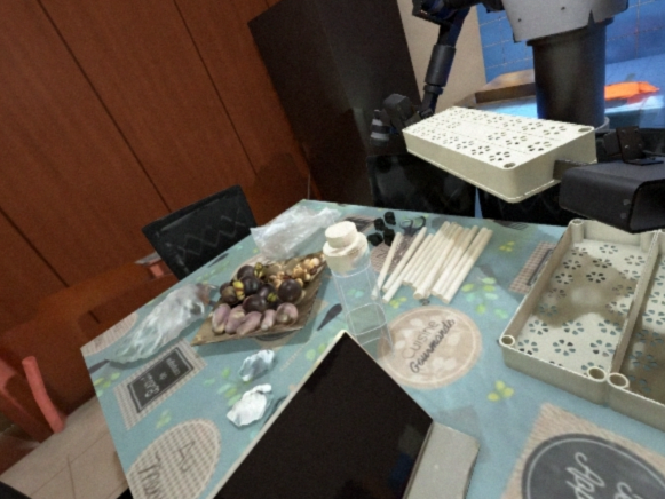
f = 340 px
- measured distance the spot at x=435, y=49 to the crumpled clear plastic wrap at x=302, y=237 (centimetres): 81
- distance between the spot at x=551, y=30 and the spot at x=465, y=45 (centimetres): 125
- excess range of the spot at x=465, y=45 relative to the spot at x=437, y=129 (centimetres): 115
